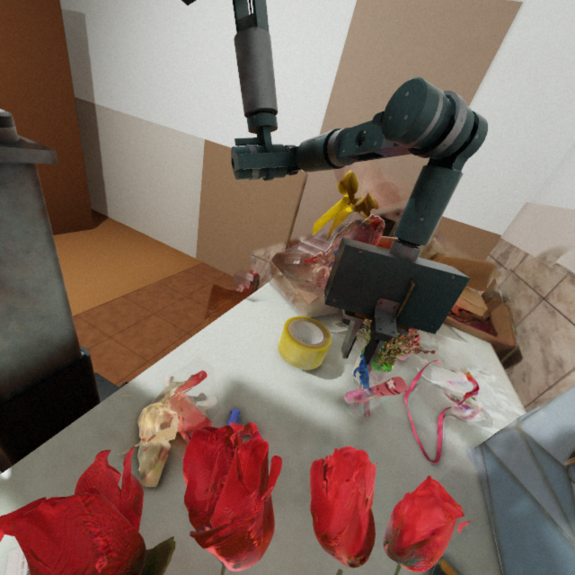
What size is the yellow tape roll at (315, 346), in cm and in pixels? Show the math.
Actual size ≈ 12.7 cm
Edges: (296, 367), (312, 319)
Apparent size = √((312 − 296)² + (367 − 319)²) = 51 px
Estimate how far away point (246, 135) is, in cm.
182.9
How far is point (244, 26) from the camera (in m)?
0.41
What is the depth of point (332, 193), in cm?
173.6
